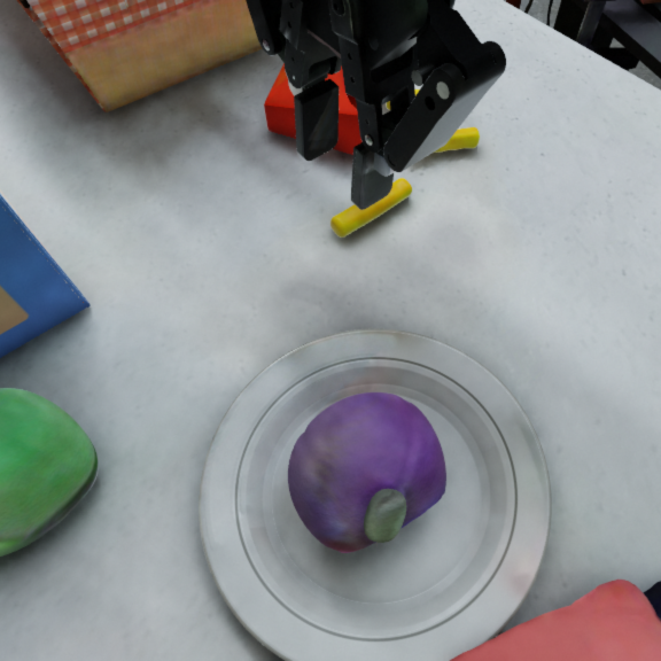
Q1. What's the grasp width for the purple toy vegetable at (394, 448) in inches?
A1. My estimate is 2.6 inches.

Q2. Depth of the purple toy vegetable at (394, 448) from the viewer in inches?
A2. Estimated at 9.4 inches.

